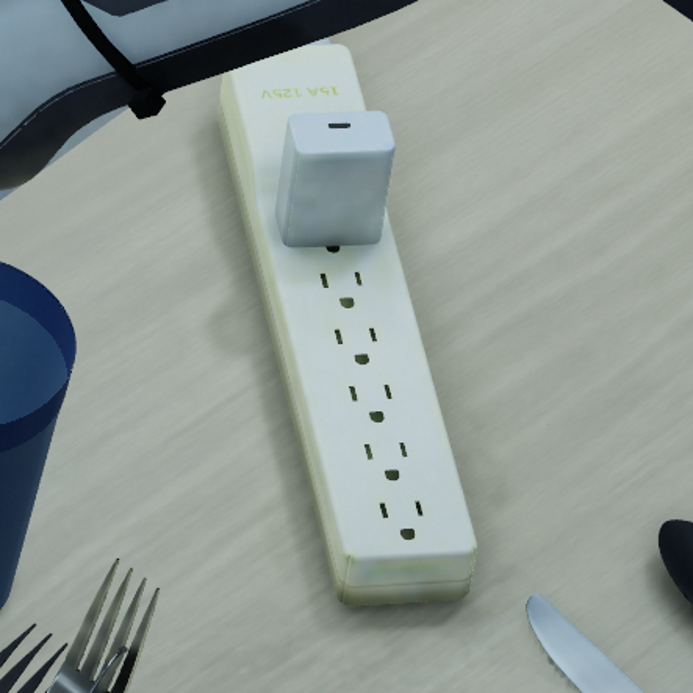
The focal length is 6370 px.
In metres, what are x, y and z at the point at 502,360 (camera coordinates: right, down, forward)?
(0.057, 0.005, 2.334)

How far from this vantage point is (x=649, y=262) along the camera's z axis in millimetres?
2379

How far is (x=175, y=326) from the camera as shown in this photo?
2.33m

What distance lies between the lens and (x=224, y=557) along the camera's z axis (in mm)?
2250

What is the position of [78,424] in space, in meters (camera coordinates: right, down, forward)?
(-0.096, 0.028, 2.288)

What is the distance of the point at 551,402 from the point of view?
7.618 ft

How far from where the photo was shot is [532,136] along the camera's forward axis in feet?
7.94

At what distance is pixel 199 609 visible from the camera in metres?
2.23

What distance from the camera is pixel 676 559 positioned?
7.418ft

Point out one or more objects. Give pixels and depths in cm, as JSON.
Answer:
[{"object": "cream power strip", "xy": [357, 459], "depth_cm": 225.6}, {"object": "white plug adapter", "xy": [313, 166], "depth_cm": 229.9}]

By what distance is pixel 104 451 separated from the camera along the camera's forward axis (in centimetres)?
228.0
